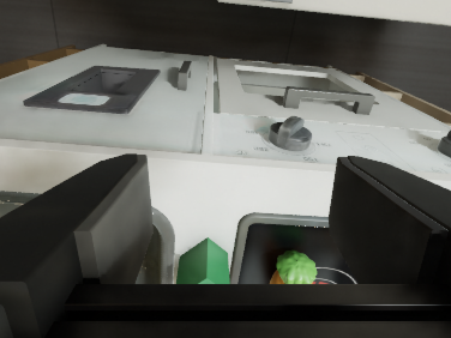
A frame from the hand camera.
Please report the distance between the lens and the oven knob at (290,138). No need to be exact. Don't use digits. Twenty-four centimetres.
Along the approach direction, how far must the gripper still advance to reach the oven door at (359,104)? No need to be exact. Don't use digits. Twenty-eight centimetres.
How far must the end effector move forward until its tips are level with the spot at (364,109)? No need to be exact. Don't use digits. Twenty-eight centimetres.
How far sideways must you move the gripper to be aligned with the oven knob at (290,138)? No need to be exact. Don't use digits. Right by six centimetres.
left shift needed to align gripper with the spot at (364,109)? No.
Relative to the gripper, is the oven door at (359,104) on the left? No.
